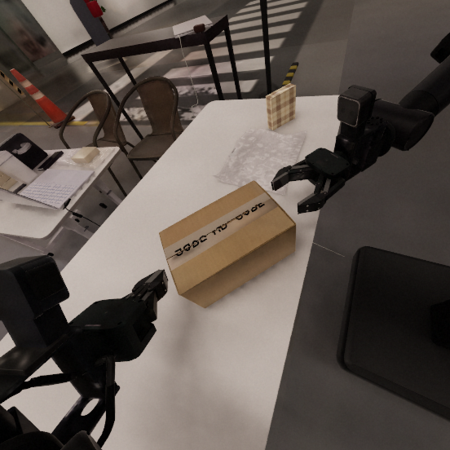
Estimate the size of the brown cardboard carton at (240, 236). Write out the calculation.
Physical size: about 22.0 cm
Edge pixels: (172, 276), (285, 211)
Size in the image = sqrt((285 - 172)^2 + (276 - 211)^2) = 130 px
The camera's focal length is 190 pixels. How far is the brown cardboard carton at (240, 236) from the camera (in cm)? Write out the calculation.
Depth = focal length * physical size / size in the image = 190 * 22.0 / 130 = 32.2 cm
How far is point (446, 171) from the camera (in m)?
1.356
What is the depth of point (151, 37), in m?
1.320
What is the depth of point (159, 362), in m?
0.333
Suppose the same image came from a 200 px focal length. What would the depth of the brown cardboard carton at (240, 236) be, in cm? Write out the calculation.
Depth = focal length * physical size / size in the image = 200 * 22.0 / 130 = 33.8 cm
